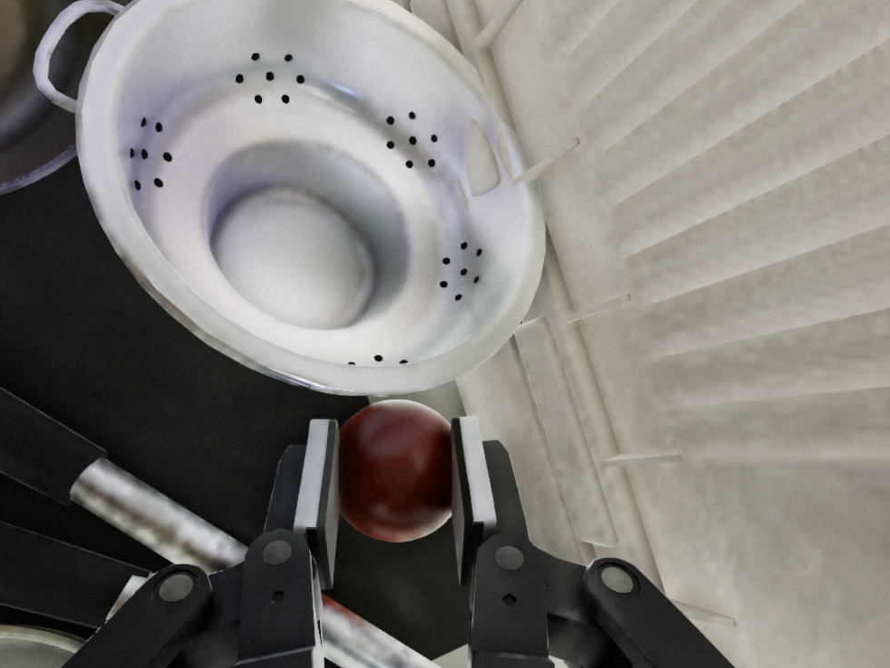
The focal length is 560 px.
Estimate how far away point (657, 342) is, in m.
0.121
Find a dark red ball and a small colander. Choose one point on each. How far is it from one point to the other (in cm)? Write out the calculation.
Dark red ball: at (410, 460), depth ~ 13.3 cm
Small colander: at (211, 125), depth ~ 13.9 cm
Gap across the image ~ 9.6 cm
Depth gap = 13.9 - 13.3 = 0.6 cm
Distance = sqrt(gap across the image**2 + depth gap**2) = sqrt(9.6**2 + 0.6**2) = 9.6 cm
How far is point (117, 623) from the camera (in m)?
0.092
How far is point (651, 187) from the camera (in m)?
0.110
